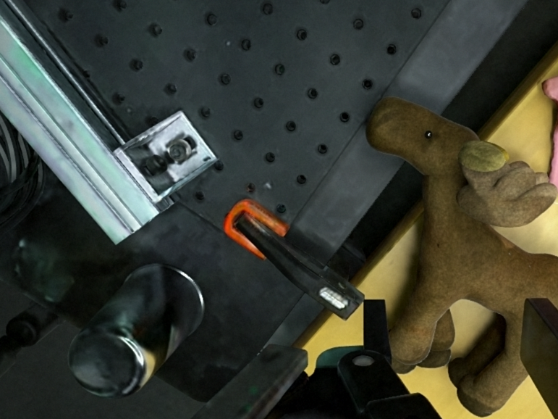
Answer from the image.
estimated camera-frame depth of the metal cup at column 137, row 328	32.7 centimetres
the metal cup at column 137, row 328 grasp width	5.4 centimetres
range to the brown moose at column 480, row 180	30.8 centimetres
